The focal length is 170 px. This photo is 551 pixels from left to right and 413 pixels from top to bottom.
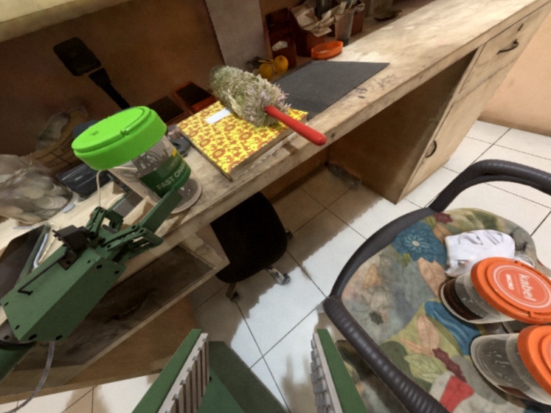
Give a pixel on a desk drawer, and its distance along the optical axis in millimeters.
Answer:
(528, 26), 642 millimeters

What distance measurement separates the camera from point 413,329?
404mm

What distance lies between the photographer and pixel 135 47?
54.7cm

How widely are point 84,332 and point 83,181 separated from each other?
1.066 feet

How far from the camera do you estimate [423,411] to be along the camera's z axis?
0.226m

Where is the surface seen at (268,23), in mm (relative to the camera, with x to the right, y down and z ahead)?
(-26, -712, 690)

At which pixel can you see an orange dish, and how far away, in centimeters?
(327, 54), 62.7 centimeters

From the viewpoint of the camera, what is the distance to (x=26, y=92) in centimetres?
48.8

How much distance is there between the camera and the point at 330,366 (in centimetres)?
5.9

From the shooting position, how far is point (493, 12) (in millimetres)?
570

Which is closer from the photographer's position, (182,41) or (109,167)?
(109,167)

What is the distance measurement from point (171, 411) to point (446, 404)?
562mm

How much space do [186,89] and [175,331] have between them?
3.254 ft

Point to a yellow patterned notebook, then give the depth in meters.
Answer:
[217, 138], 0.404 meters

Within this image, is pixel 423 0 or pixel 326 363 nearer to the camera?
pixel 326 363

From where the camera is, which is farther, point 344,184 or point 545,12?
point 344,184

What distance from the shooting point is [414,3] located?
0.846 m

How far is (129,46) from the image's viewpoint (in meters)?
0.539

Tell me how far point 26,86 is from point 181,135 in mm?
441

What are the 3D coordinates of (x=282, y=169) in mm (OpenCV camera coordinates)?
(17, -78, 368)
